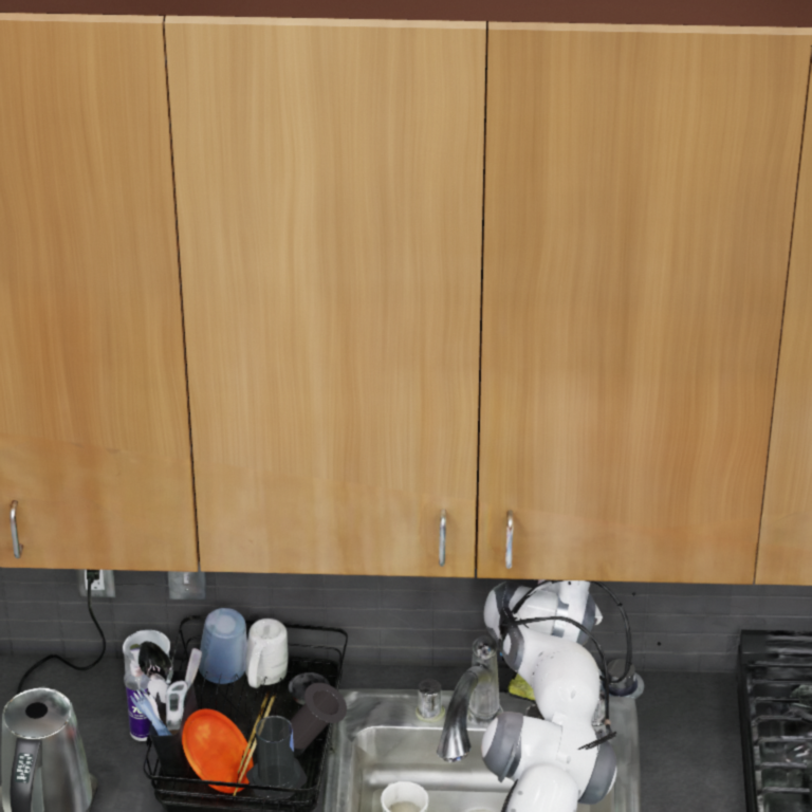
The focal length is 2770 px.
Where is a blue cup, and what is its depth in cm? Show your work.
Position in the image: (221, 654)
Edge pixels: (201, 643), (246, 647)
Size in the image = sqrt((246 - 201)^2 + (647 - 643)^2) = 45 px
True size ≈ 8.2 cm
Distance from the camera = focal length * true size / size in the image = 2770 * 8.2 / 45 = 504.8 cm
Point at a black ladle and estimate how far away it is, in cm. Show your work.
Position in the image: (160, 664)
Edge pixels: (138, 656), (173, 667)
Size in the image = sqrt((173 - 138)^2 + (667 - 656)^2) = 37 px
True size ≈ 6.3 cm
Distance from the camera = focal length * true size / size in the image = 2770 * 6.3 / 37 = 471.6 cm
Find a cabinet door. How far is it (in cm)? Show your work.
Position in the image: (586, 288)
Edge pixels: (482, 300), (783, 306)
Size in the image = sqrt((783 - 482)^2 + (306 - 300)^2) = 301 px
True size ≈ 45.4 cm
Distance from the camera = focal length * true size / size in the image = 2770 * 45.4 / 301 = 417.8 cm
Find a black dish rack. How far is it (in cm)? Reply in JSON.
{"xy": [161, 778], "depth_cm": 474.0}
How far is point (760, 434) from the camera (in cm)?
434.4
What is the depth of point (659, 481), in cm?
441.5
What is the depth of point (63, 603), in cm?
504.6
